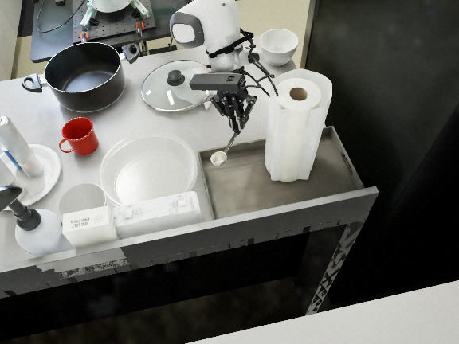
Between the white printed box at 88,223 and the black cooking pot at 85,63, which is nearer the lens?
=> white printed box
Please tell me how long the white paper towel roll is. [meters] Digits only.
=> 0.297
To pick up the white printed box at 88,223, how wide is it across (meters)? Digits only.
=> 0.112
